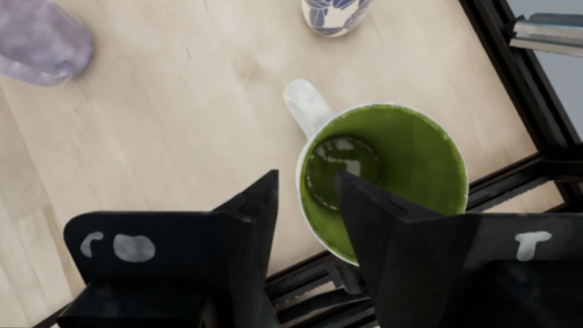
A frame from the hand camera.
- distance from camera to the spot at (259, 234) (centimeters): 7
- depth margin the spot at (114, 181) over the spot at (432, 149) (centimeters): 8
- range to the spot at (252, 86) (centimeters): 22
- the spot at (34, 283) distance to camera (centimeters): 23
- the spot at (540, 237) z-depth (centimeters): 4
- measured depth of the spot at (188, 9) (centimeters): 22
